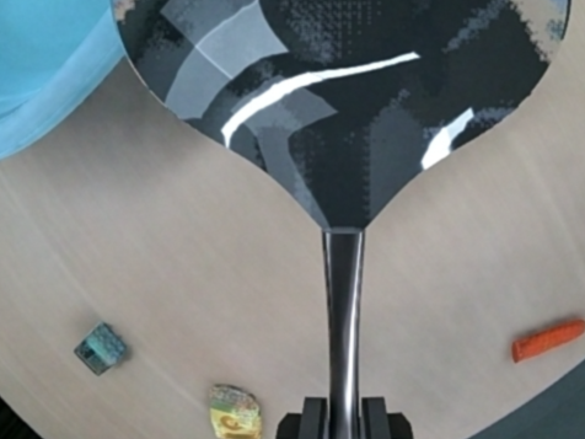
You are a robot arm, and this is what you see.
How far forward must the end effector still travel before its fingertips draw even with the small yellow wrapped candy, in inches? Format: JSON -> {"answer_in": 4.0}
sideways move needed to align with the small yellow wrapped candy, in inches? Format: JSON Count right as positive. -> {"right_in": -3.0}
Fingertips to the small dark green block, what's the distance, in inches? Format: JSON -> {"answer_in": 7.8}
